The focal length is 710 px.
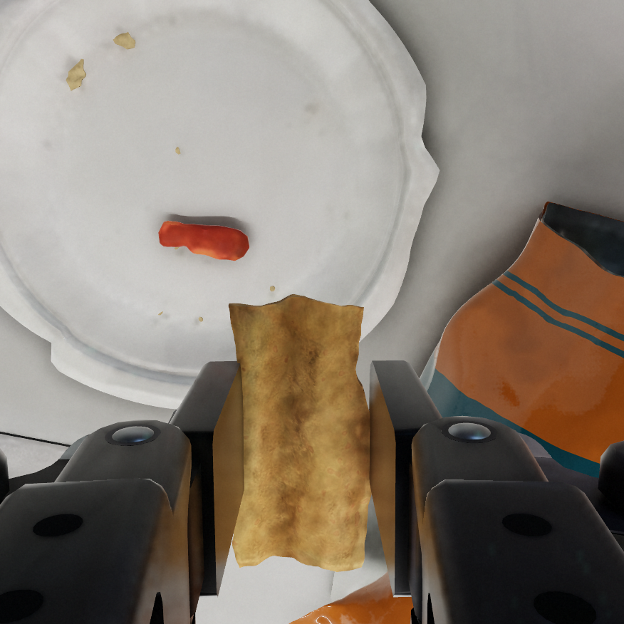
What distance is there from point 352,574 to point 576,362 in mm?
124

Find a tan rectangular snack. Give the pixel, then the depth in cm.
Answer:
[286, 518], 12.5 cm

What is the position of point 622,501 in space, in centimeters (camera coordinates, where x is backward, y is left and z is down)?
(-6.9, -3.0, 1.8)

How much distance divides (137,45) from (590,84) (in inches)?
5.74

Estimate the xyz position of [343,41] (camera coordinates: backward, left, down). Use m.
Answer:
(-0.216, -0.010, -0.083)

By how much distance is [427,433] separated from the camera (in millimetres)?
76

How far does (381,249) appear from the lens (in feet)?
0.74

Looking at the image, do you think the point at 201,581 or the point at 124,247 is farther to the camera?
the point at 124,247

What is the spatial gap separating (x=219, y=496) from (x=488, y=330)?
133 mm

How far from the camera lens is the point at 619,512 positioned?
2.75 inches

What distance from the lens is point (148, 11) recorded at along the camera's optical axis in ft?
0.72

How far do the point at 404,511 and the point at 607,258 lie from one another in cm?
17.1

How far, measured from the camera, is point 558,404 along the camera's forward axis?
6.87 inches

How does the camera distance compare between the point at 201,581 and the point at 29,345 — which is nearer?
the point at 201,581

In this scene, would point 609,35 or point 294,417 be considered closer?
point 294,417

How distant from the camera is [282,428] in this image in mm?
122

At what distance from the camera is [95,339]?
9.07 inches

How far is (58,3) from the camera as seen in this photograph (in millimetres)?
210
